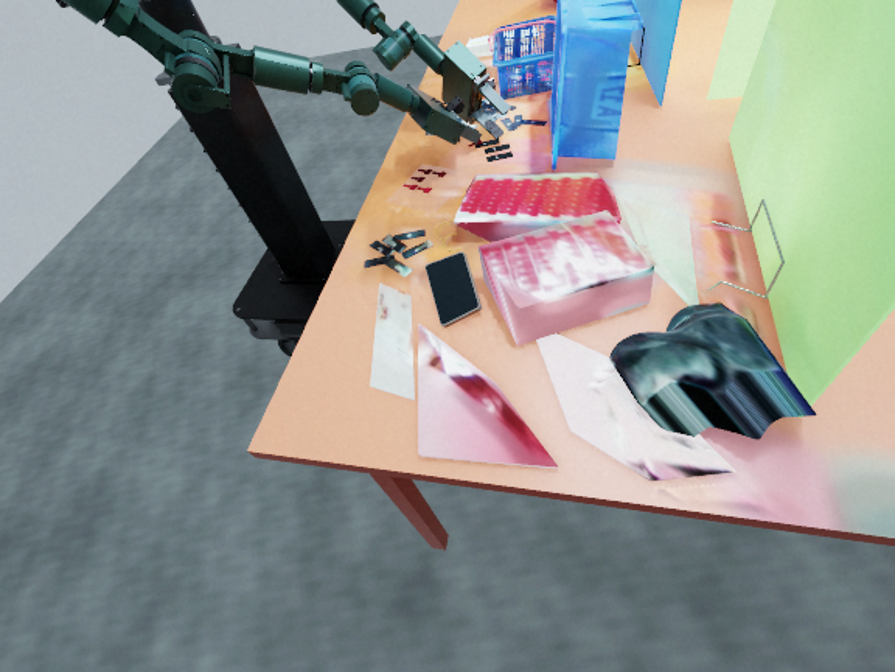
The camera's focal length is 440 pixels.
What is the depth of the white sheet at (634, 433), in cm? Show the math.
Actual size ~ 23.7 cm
Edge pixels: (540, 353), (686, 477)
Apparent size = sqrt((686 - 540)**2 + (477 - 353)**2) = 192 px
Depth = focal length * actual size / apparent size = 440 * 23.7 / 192 = 54.3 cm
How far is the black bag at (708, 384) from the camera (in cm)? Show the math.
Actual size ~ 15.8 cm
Edge pixels: (655, 423), (765, 343)
Apparent size = sqrt((765 - 655)**2 + (423 - 343)**2) = 136 px
Depth = focal length * actual size / apparent size = 440 * 15.8 / 136 = 51.1 cm
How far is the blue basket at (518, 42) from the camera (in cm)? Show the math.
Actual size ~ 19.2 cm
Edge pixels: (520, 21), (534, 93)
Apparent size = sqrt((534 - 520)**2 + (93 - 21)**2) = 73 px
Depth = focal length * actual size / apparent size = 440 * 19.2 / 73 = 115.7 cm
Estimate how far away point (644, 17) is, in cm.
108.1
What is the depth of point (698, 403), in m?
0.532
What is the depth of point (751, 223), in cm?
72.4
